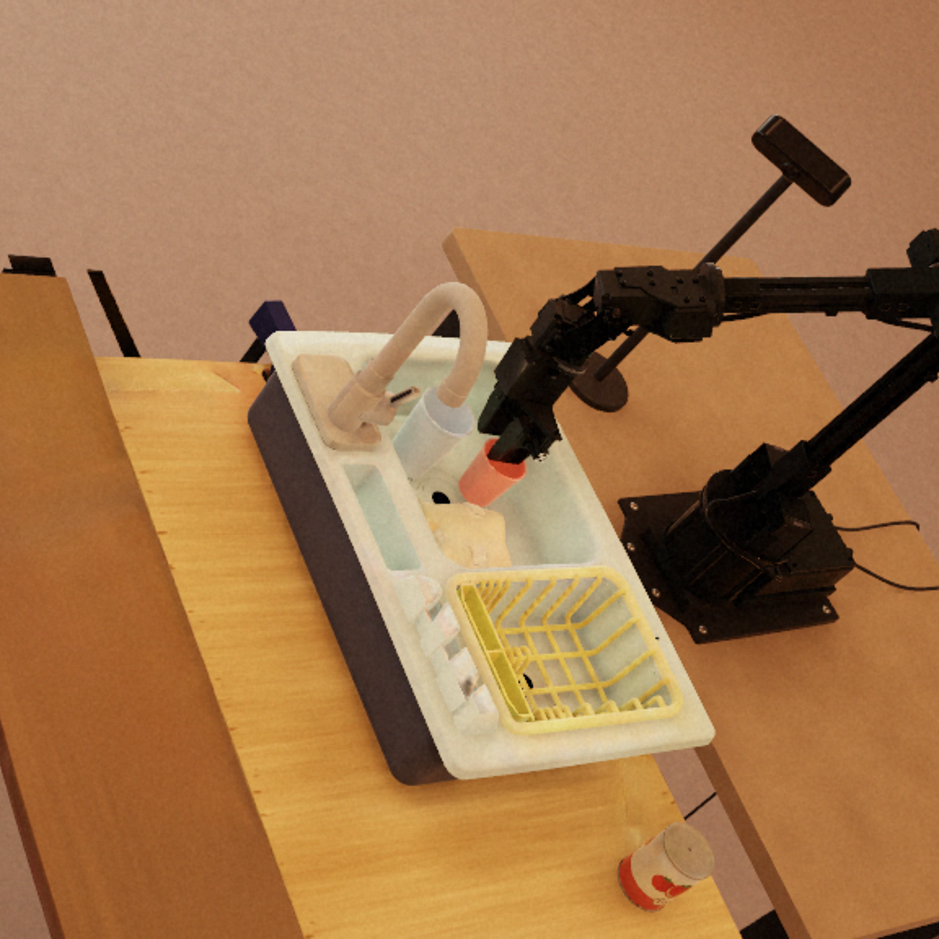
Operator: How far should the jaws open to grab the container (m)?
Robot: 0.04 m
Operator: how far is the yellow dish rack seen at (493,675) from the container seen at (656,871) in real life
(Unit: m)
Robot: 0.20 m
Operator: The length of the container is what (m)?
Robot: 0.07 m
